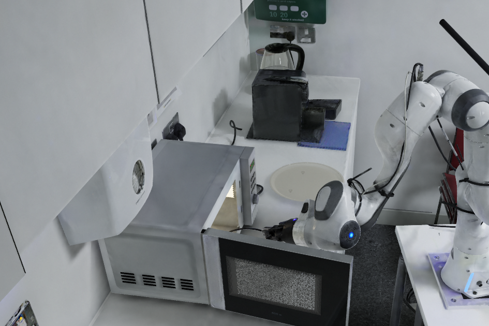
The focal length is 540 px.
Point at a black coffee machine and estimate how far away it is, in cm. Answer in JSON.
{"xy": [277, 94], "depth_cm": 209.6}
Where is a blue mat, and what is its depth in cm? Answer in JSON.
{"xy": [332, 136], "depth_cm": 224.3}
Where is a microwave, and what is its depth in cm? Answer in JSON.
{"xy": [182, 235], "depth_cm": 129.3}
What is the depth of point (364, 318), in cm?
262.9
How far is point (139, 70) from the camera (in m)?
0.873
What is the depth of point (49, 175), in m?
0.651
